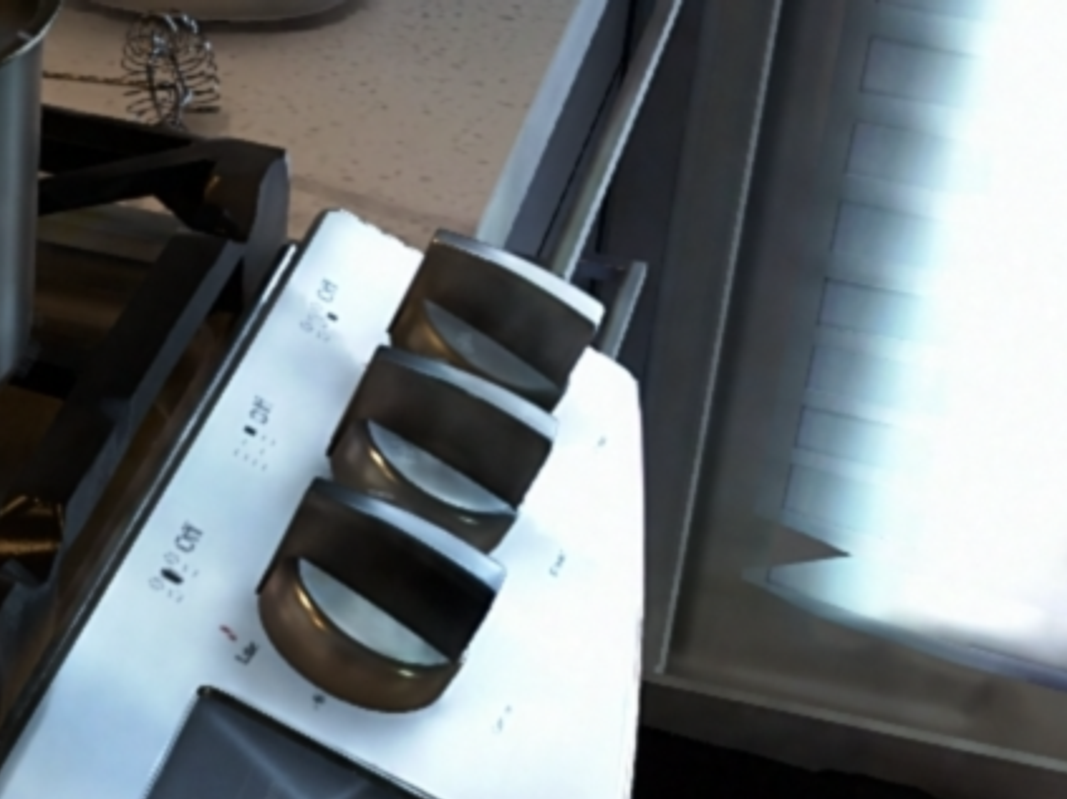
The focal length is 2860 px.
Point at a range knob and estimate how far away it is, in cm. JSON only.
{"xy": [339, 608], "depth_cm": 68.5}
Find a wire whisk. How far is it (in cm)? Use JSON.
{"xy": [187, 18], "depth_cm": 92.6}
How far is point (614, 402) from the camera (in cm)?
84.3
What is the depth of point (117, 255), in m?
0.872
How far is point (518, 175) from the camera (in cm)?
99.7
